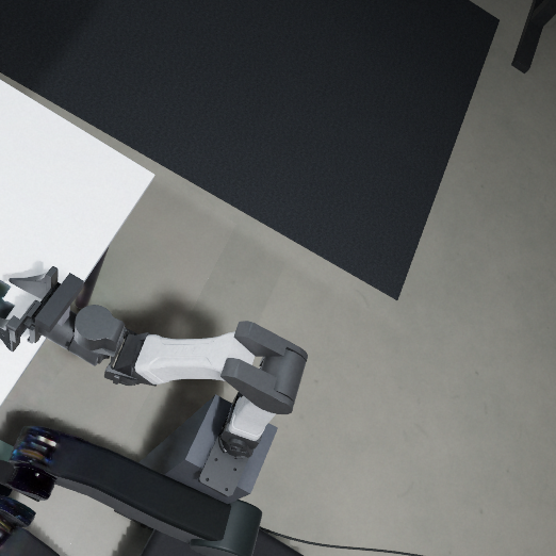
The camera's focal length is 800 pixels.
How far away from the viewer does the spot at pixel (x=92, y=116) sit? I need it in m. ~2.55 meters
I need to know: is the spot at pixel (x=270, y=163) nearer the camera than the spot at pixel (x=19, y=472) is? nope
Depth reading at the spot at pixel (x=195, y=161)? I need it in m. ~2.63 meters
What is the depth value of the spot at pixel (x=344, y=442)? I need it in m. ~2.44 meters
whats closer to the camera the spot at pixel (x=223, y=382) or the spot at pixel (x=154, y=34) the spot at pixel (x=223, y=382)
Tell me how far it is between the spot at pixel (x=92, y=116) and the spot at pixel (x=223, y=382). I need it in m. ~0.95 meters
